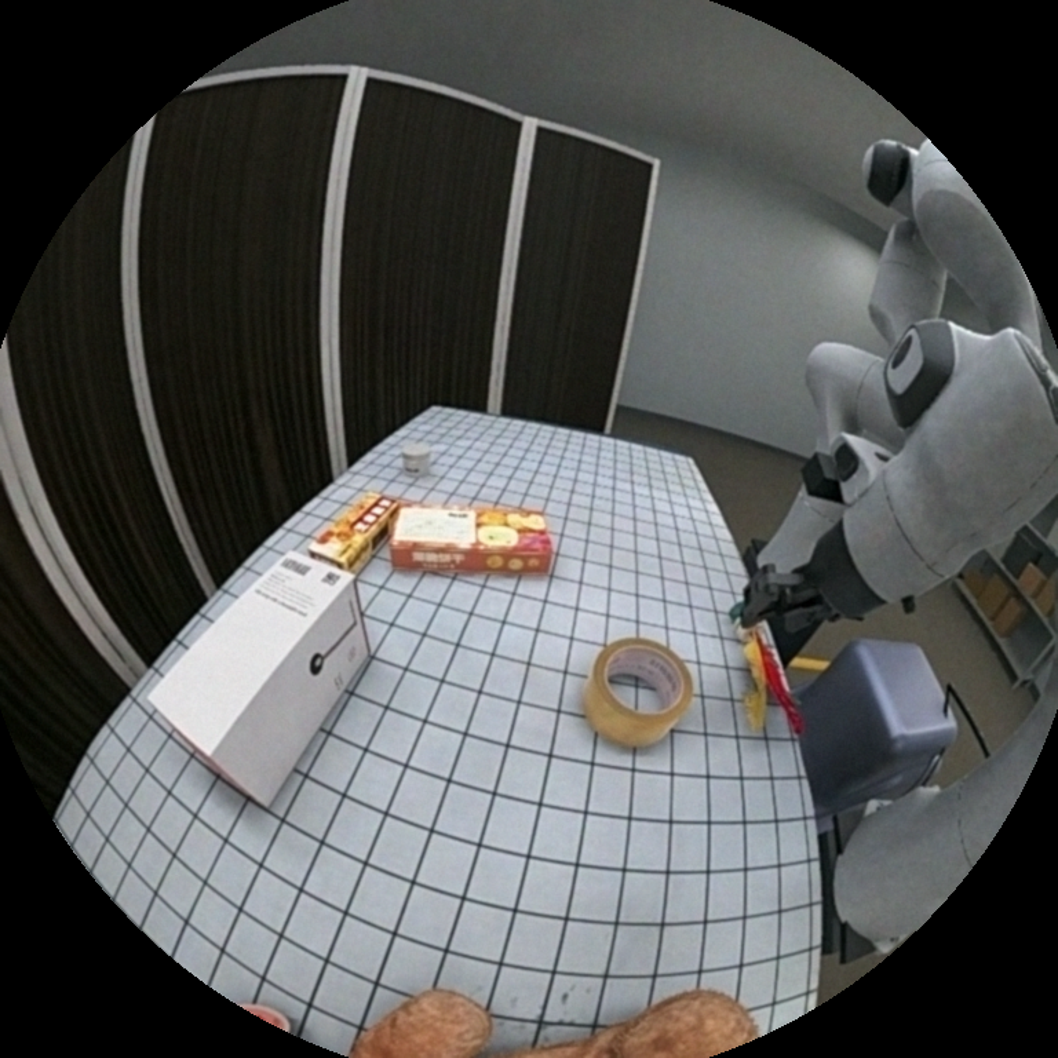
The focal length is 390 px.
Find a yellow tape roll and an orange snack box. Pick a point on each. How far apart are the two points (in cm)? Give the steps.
Yellow tape roll: at (653, 661), depth: about 35.7 cm
Orange snack box: at (427, 547), depth: about 44.8 cm
Offset in the image plane: about 27.0 cm
Depth offset = 44.8 - 35.7 = 9.1 cm
Distance = sqrt(offset in the image plane^2 + depth offset^2) = sqrt(27.0^2 + 9.1^2) = 28.5 cm
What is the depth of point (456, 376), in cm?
122.9
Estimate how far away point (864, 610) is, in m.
0.201
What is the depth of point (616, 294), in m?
1.281
